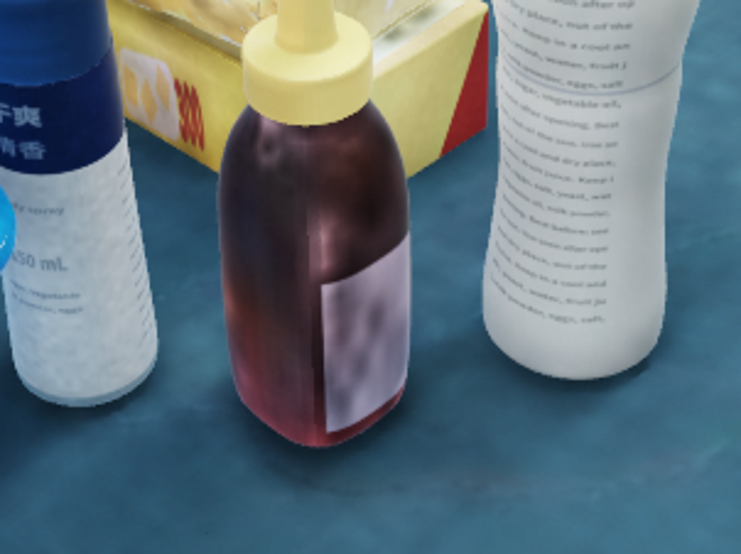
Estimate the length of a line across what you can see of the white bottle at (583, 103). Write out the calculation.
Real size ≈ 5.6 cm
Opposite edges: (498, 100), (677, 107)
Size in pixels = √((677 − 498)² + (107 − 100)²) = 179 px
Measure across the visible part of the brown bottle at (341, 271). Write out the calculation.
Real size ≈ 6.2 cm
Opposite edges: (221, 276), (411, 269)
Size in pixels = √((411 − 221)² + (276 − 269)²) = 190 px
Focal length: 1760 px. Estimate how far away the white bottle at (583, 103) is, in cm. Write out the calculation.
Distance = focal length × real size ÷ size in pixels = 1760 × 5.6 ÷ 179 = 55.1 cm
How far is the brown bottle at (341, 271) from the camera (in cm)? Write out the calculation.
Distance = focal length × real size ÷ size in pixels = 1760 × 6.2 ÷ 190 = 57.4 cm
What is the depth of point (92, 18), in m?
0.537
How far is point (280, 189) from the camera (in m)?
0.534
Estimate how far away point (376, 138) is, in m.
0.540
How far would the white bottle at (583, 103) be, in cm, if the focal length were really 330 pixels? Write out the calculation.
Distance = focal length × real size ÷ size in pixels = 330 × 5.6 ÷ 179 = 10.3 cm
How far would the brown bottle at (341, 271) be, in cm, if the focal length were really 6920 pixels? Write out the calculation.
Distance = focal length × real size ÷ size in pixels = 6920 × 6.2 ÷ 190 = 225.8 cm
